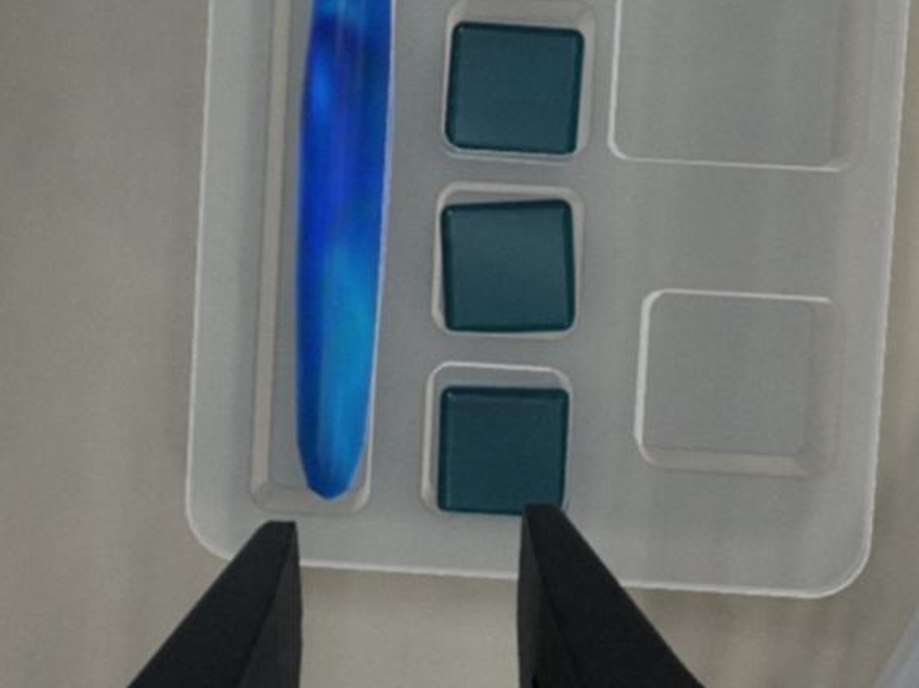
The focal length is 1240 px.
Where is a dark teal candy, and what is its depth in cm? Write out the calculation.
Position in the image: (512, 96)
Edges: (509, 151), (518, 24)
Size in the image = √((518 − 509)² + (151 − 24)²) = 127 px
Actual size ≈ 1.9 cm
Distance = focal length × actual size / size in the image = 1240 × 1.9 / 127 = 18.6 cm
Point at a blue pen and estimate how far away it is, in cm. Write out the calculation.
Position in the image: (336, 127)
Edges: (303, 73), (390, 77)
Size in the image = √((390 − 303)² + (77 − 73)²) = 87 px
Actual size ≈ 1.3 cm
Distance = focal length × actual size / size in the image = 1240 × 1.3 / 87 = 18.5 cm
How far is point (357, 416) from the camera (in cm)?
18.8
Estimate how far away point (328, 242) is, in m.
0.183
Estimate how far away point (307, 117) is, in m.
0.185
